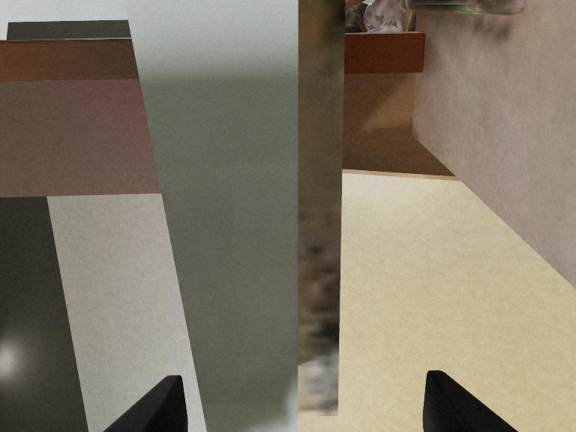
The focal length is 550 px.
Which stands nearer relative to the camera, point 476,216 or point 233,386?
point 233,386

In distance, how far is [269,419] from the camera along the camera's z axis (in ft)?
0.352

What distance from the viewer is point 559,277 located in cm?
72.8

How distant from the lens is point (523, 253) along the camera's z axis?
28.82 inches

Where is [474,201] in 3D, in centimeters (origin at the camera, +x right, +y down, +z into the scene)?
(24.6, -1.9, 72.9)

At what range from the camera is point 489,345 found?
790mm

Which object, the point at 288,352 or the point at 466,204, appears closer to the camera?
the point at 288,352

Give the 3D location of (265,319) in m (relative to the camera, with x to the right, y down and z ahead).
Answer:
(-0.004, 0.017, 0.089)

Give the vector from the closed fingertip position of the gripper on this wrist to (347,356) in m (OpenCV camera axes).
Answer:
(0.090, 0.184, 0.757)

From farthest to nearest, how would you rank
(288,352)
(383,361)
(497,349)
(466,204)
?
(383,361), (497,349), (466,204), (288,352)

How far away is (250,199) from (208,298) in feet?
0.066

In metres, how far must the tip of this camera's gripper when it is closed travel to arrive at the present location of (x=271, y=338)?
0.027

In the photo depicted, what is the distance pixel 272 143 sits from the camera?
0.225ft

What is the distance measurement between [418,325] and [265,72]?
796 millimetres

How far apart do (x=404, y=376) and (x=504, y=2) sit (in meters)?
0.576

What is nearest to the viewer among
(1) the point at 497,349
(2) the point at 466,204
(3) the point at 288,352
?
(3) the point at 288,352

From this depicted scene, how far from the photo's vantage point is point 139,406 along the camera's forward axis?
0.094 m

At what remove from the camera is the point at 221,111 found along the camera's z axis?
0.215 ft

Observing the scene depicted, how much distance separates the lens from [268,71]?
0.063 metres

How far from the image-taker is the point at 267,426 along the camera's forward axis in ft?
0.357

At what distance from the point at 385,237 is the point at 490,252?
14.1 cm

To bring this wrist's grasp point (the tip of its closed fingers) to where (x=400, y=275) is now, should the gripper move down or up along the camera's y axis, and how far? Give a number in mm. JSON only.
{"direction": "down", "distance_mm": 49}

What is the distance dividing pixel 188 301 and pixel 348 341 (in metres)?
0.804

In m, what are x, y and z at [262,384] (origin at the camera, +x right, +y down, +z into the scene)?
(-0.005, 0.030, 0.100)

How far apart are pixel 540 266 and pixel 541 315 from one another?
0.237 feet

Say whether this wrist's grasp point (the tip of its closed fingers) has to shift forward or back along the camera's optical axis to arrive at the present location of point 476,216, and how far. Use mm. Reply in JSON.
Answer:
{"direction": "forward", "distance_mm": 622}
